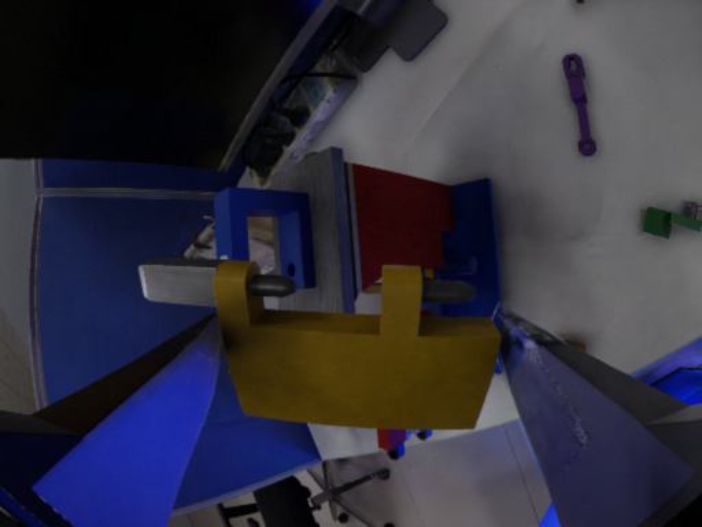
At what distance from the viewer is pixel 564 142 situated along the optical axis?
26.1 cm

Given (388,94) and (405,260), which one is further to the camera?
(388,94)

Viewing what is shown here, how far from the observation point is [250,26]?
27.9 centimetres

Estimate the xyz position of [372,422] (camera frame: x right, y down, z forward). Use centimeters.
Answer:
(0.7, 5.0, 10.1)

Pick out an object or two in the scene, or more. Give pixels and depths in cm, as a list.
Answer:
- link [579,91]: 22.9 cm
- office chair [294,508]: 118.9 cm
- green block [664,221]: 18.5 cm

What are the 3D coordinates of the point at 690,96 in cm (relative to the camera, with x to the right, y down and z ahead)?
(28.6, -14.1, 16.4)

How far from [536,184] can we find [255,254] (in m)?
0.418

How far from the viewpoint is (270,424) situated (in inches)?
21.52

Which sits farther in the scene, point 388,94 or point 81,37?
point 388,94

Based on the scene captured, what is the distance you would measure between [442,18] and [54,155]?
50.1cm

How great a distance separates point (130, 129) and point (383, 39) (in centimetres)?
34.5

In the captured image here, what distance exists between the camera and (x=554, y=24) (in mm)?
244

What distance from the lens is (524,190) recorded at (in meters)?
0.296

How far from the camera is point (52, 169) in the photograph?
17.55 inches

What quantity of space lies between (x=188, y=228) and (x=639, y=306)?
28.70 inches

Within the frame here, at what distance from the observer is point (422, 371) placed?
0.089m

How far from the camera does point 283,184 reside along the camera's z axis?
0.249 m

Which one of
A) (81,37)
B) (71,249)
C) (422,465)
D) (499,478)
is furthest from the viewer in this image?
(422,465)
